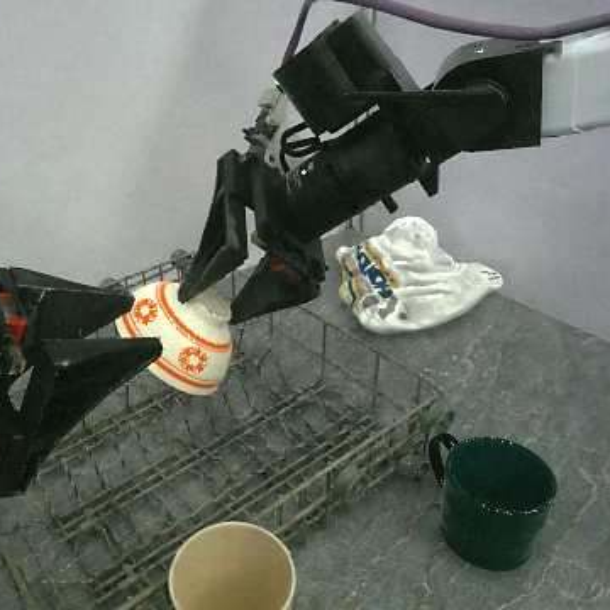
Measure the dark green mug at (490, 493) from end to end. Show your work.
True size ~ 11.7 cm
Edges: (483, 569), (496, 437)
Apparent size = sqrt((496 - 483)**2 + (569 - 437)**2) = 133 px
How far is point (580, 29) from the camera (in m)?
0.344
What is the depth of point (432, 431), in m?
0.695
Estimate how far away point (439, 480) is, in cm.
60.7
